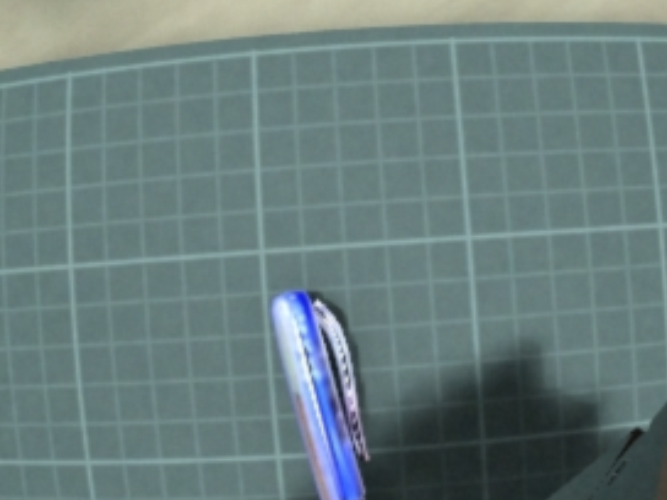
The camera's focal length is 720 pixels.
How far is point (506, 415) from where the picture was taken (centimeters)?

20.7 cm

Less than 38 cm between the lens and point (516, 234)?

yes

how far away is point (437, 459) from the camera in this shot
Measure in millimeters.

207 mm

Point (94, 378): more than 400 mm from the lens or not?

no

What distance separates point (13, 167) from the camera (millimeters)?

219 mm

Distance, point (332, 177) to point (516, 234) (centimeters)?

5.7 cm

